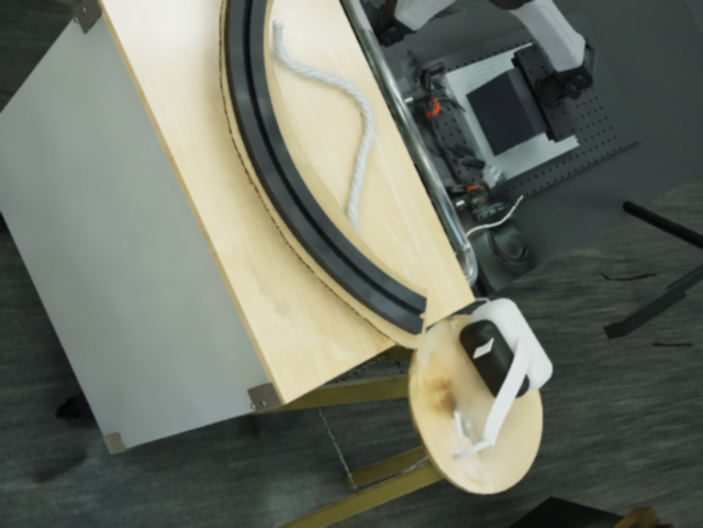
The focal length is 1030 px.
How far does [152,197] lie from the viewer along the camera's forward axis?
167.3cm

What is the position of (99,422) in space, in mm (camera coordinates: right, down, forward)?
(-528, 332, 2154)

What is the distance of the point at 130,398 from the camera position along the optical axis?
2.00 metres

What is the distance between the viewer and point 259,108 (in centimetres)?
160.7

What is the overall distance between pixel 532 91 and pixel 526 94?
1.3cm

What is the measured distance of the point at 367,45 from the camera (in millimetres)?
1896

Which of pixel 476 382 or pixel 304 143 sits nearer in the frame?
pixel 304 143

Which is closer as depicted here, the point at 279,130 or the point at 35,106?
the point at 279,130

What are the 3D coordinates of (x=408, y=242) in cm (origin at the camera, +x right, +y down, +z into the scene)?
(9.9, -3.7, 179.9)

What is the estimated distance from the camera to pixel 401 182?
5.992 ft

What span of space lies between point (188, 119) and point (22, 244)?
701 millimetres

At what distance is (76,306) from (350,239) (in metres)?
0.68

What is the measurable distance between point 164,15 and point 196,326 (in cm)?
50.4

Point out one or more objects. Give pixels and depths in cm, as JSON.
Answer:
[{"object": "white rope", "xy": [369, 136], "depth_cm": 178.8}, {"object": "white vr headset", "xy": [508, 343], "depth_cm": 187.8}]

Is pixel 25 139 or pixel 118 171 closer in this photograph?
pixel 118 171

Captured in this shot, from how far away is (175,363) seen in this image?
1.81m

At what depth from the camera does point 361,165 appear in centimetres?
176.2

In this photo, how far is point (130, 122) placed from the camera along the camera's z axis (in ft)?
5.39
